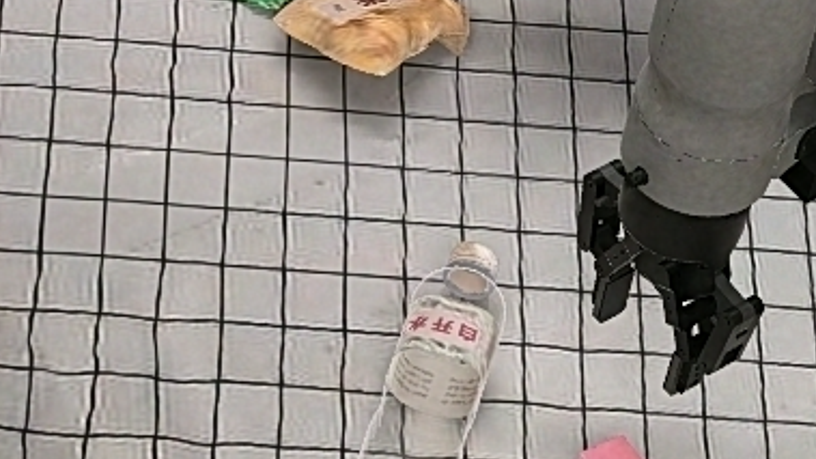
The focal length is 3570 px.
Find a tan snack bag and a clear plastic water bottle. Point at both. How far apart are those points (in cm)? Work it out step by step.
Tan snack bag: pixel (352, 7), depth ≈ 236.8 cm
Clear plastic water bottle: pixel (451, 304), depth ≈ 218.5 cm
Gap across the image ≈ 20.8 cm
Depth gap = 236.8 − 218.5 = 18.3 cm
Distance = √(gap across the image² + depth gap²) = √(20.8² + 18.3²) = 27.7 cm
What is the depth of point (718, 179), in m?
1.98
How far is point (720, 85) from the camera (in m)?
1.92
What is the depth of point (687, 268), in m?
2.06
